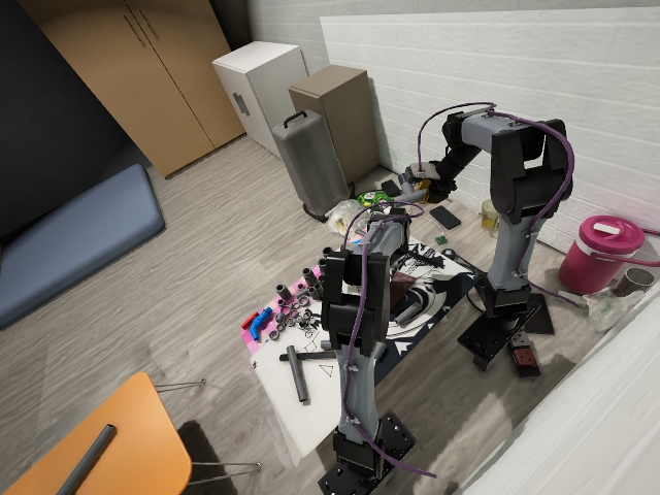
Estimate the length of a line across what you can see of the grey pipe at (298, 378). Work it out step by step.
Actual span ~ 14.2 cm
Edges: (290, 345), (304, 401)
Span in pixels = sqrt((304 - 290)**2 + (401 - 345)**2) = 58 px
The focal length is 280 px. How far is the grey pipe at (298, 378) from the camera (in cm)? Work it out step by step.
Distance = focal length * actual span / span in pixels = 280 * 14.2 / 58 = 68.6 cm
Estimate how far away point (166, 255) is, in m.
1.74
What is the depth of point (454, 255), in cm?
116.8
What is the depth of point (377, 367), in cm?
69.8
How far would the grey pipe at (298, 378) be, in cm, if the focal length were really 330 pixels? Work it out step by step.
Distance = focal length * actual span / span in pixels = 330 * 14.2 / 58 = 80.8 cm
